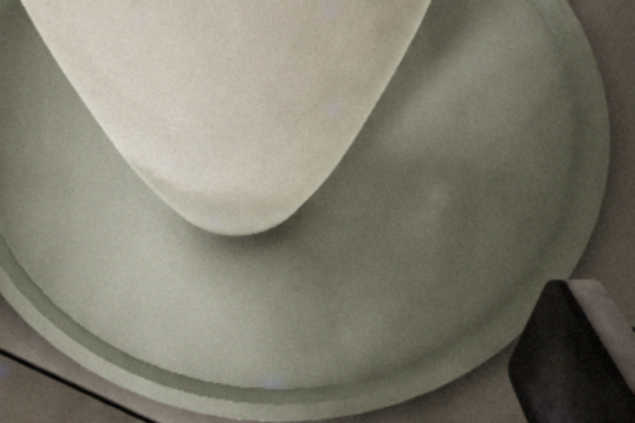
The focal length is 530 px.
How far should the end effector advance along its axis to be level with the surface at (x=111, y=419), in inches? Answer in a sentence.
For the fingertips to be even with the surface at (x=111, y=419), the arm must advance 1.4 in.
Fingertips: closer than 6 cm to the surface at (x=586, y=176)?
nope
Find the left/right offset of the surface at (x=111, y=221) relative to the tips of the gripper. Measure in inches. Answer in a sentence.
The left-right offset of the surface at (x=111, y=221) with respect to the end effector is 1.5 in left.
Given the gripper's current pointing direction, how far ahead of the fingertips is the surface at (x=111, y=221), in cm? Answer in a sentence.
The approach-axis offset between the TCP and the surface at (x=111, y=221) is 5.7 cm.
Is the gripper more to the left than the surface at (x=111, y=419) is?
nope
